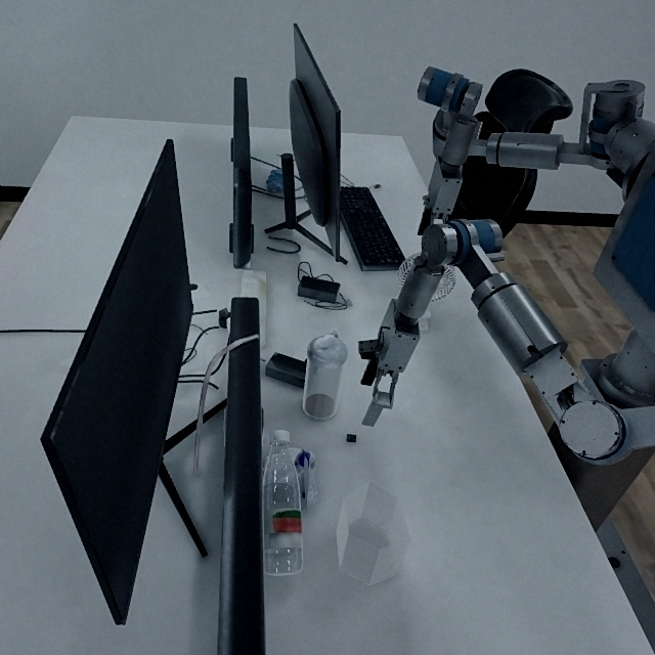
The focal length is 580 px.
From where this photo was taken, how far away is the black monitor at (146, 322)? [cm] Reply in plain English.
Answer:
Around 81.2 centimetres.
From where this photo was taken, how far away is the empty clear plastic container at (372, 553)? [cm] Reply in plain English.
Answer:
Around 85.3 centimetres.
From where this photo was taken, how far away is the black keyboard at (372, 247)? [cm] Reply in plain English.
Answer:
Around 163.0 centimetres.
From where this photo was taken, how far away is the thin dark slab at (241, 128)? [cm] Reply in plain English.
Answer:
Around 159.1 centimetres.
